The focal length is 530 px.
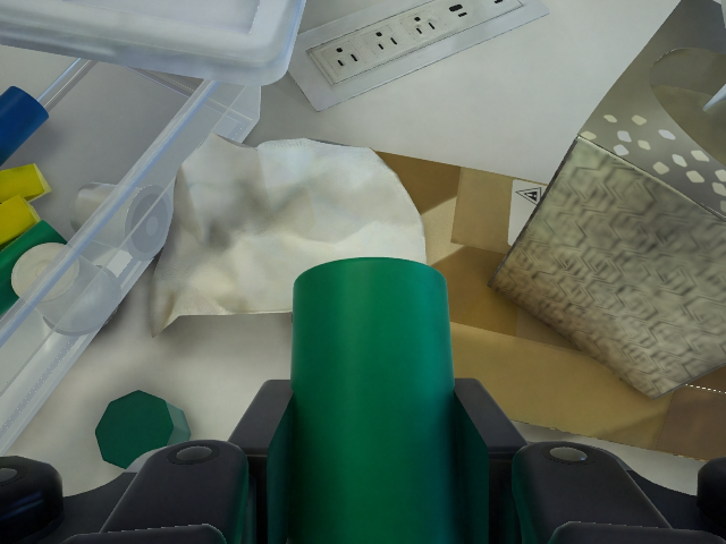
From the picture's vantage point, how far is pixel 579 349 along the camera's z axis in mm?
295

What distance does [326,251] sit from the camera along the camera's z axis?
0.995 feet

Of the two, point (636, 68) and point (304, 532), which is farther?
point (636, 68)

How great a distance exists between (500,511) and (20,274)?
1.034 ft

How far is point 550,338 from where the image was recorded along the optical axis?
0.975 feet

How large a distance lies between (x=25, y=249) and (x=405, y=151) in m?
0.263

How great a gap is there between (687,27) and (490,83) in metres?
0.216

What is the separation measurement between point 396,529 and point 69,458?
30.0cm

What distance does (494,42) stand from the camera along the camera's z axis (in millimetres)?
451

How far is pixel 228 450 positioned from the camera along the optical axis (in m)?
0.061

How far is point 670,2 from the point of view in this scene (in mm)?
482

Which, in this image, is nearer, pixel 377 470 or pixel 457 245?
pixel 377 470

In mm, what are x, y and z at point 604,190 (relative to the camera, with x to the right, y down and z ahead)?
(94, -31, 206)

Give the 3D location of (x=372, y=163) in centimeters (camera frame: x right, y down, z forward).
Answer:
(0.6, -6.9, 33.9)

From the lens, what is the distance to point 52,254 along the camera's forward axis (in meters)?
0.305

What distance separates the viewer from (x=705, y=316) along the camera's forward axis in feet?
0.719

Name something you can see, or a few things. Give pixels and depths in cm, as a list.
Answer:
- white crumpled tissue (275, 195): 31.3 cm
- green block (387, 431): 8.2 cm

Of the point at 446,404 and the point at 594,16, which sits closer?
the point at 446,404
